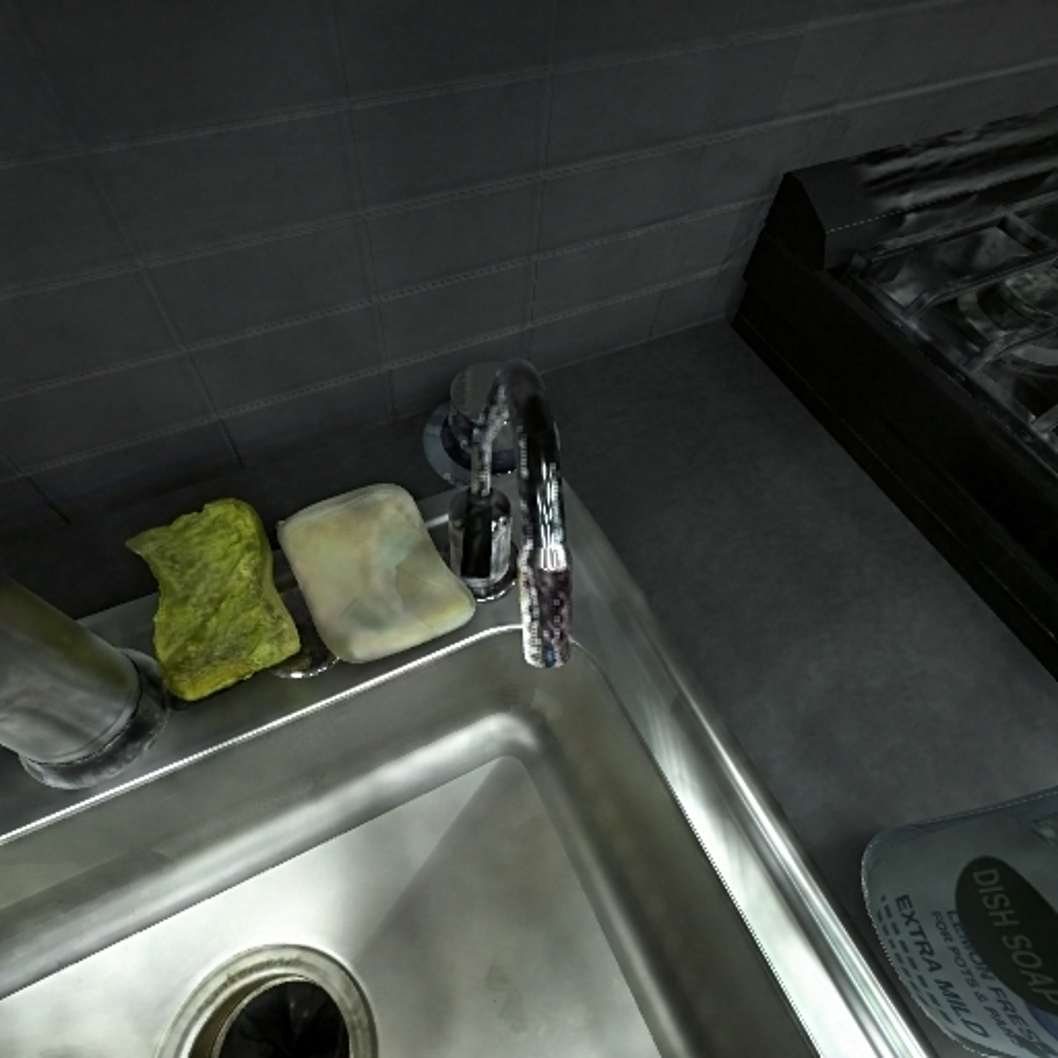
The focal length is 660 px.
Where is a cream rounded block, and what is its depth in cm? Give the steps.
Position in the image: (387, 583)
Endpoints: (305, 601), (433, 545)
Apparent span = sqrt((433 - 305)^2 + (601 - 545)^2) = 140 px
Actual span ≈ 7.2 cm
Depth = focal length * actual span / apparent span = 660 * 7.2 / 140 = 33.9 cm
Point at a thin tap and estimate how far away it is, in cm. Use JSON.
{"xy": [542, 474], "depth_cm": 12.6}
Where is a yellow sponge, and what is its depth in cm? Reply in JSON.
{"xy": [226, 558], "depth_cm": 34.2}
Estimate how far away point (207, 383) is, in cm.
34.1
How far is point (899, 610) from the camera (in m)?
0.381
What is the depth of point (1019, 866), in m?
0.206
